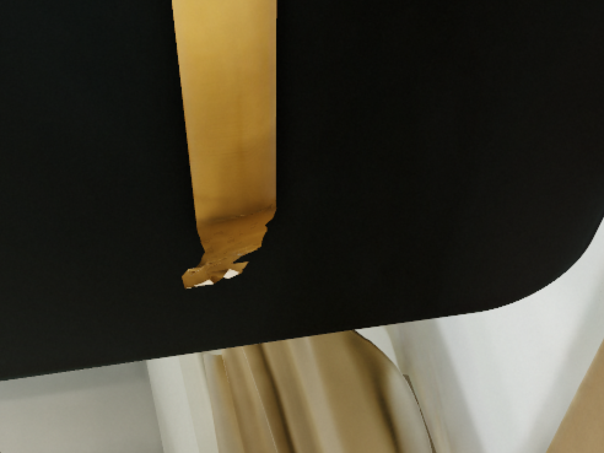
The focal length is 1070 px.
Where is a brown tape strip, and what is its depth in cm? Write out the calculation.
Location: (226, 52)
Edges: (180, 77), (275, 77)
Span in pixels = 275 - 180 = 95 px
True span: about 4.5 cm
Distance from the camera = focal length * true span / span in pixels = 1070 * 4.5 / 95 = 50.7 cm
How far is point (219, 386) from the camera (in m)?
0.982
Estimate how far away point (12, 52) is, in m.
0.463
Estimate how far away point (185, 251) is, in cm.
60.0
